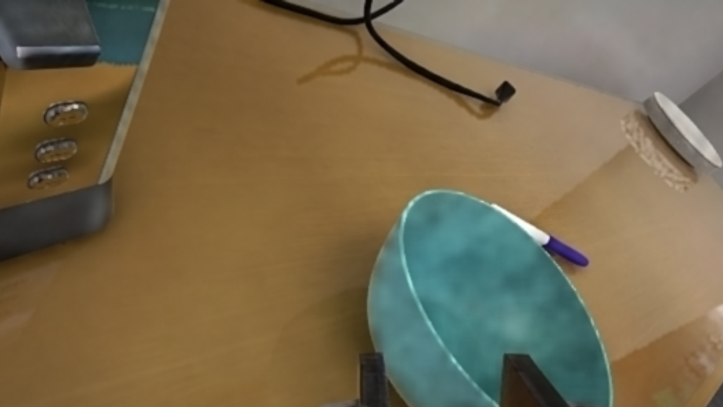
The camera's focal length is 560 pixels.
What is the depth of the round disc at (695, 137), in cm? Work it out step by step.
Actual size ≈ 22.8 cm
Endpoints: (655, 92), (721, 166)
Size in the image = sqrt((721 - 655)^2 + (166 - 92)^2) = 99 px
Distance from the camera = focal length * actual size / size in the image = 560 * 22.8 / 99 = 129.0 cm
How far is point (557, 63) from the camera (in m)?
1.062
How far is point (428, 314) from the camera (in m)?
0.390
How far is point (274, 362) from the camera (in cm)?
29.5
